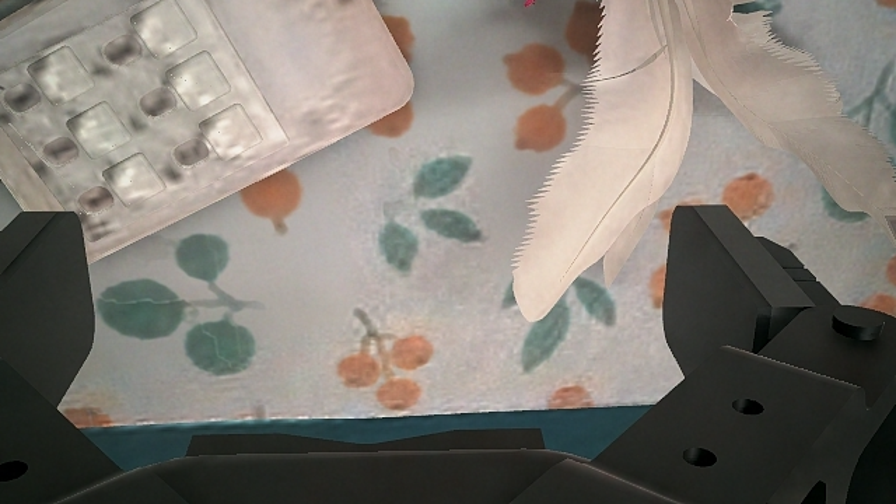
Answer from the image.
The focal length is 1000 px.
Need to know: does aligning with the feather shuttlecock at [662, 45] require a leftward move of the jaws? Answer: no
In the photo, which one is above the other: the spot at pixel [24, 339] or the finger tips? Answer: the finger tips
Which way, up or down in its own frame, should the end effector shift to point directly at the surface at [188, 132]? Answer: down
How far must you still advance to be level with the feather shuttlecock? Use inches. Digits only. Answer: 8.7
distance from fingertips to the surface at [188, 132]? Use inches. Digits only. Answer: 10.6
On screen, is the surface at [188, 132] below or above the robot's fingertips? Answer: above
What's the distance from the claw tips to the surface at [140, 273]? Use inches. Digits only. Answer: 12.5
